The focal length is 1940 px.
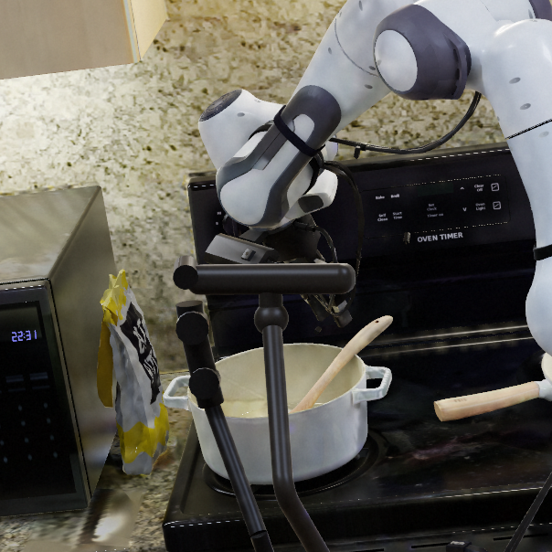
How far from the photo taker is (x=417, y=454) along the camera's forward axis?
2617 mm

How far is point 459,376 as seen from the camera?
2.851m

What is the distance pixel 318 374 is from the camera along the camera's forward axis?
2.725 m

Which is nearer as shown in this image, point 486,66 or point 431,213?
point 486,66

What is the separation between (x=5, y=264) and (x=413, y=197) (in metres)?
0.636

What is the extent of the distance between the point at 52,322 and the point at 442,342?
0.665 m

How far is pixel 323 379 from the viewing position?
104.45 inches

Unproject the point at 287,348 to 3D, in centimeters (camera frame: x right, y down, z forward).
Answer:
(1.6, 10.2, 273.0)

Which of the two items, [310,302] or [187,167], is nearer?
[310,302]

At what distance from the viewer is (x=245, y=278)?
1944mm

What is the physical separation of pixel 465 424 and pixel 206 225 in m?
0.547

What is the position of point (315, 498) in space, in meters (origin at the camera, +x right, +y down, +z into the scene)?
(0.052, 0.290, 2.535)

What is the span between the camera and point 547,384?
262.8cm

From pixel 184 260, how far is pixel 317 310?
699 mm

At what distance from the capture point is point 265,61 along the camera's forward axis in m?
2.993

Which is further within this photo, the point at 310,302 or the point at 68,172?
the point at 68,172

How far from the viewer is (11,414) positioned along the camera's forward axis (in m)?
2.657
